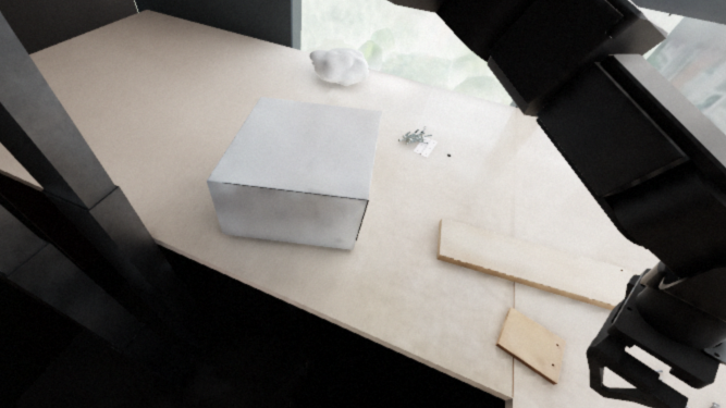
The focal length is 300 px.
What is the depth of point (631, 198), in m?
0.252
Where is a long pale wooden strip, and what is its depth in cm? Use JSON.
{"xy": [468, 243], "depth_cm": 51.9}
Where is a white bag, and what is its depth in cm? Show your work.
Pixel: (342, 73)
Edges: (313, 66), (367, 66)
Size in the image = 367 - 313 = 54 px
True size ≈ 15.1 cm
Depth = focal length * true size / size in the image = 300 * 15.1 / 54 = 83.9 cm
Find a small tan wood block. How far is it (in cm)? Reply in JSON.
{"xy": [516, 335], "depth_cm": 42.8}
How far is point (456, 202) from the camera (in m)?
0.598
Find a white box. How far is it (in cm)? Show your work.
Pixel: (302, 158)
Edges: (218, 162), (370, 180)
Size in the image = sqrt((370 - 218)^2 + (180 - 162)^2) = 153 px
True size ≈ 21.9 cm
Depth = focal length * true size / size in the image = 300 * 21.9 / 153 = 42.9 cm
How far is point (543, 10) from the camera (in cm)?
27.7
